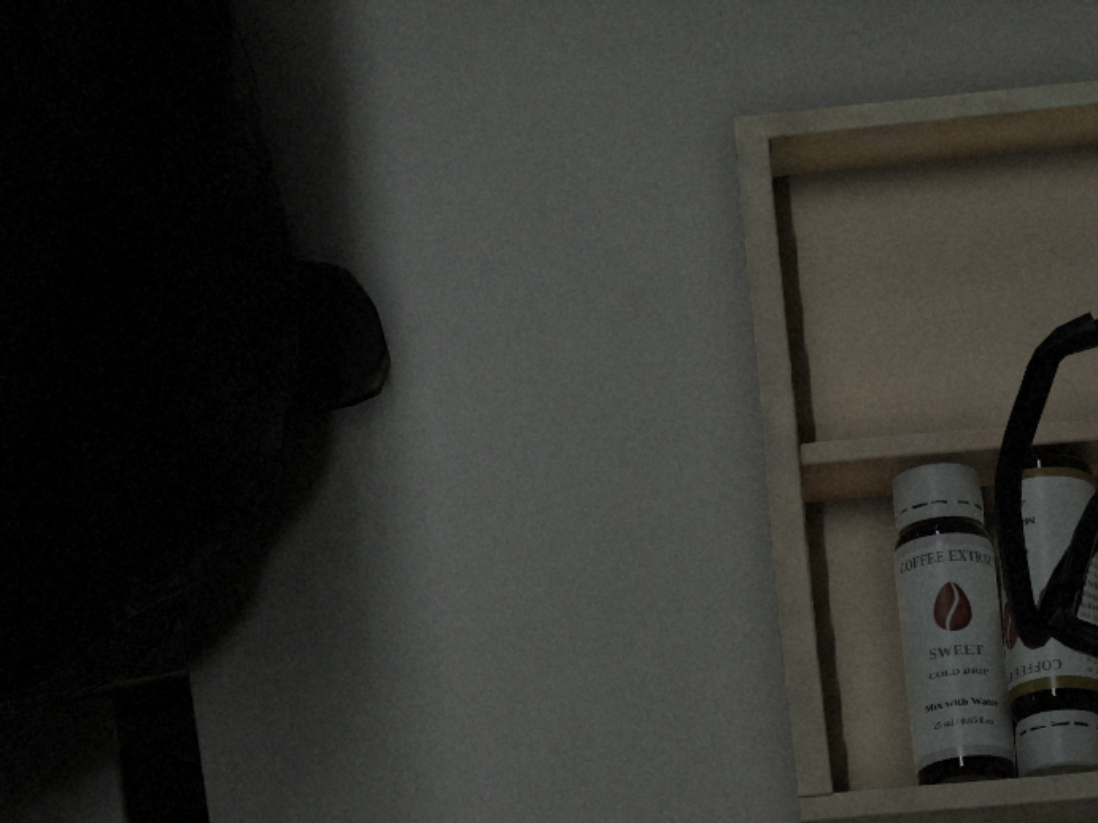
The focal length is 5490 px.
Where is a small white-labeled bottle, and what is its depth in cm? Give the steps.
Location: (943, 717)
Edge pixels: (904, 655), (1003, 645)
Size in the image = sqrt((1003 - 904)^2 + (655 - 645)^2) = 100 px
Physical size: about 2.4 cm
Distance from the camera = focal length * physical size / size in the image = 5490 * 2.4 / 100 = 131.8 cm
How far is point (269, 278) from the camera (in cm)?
130.0
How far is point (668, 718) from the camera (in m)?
1.31
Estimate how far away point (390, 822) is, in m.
1.30
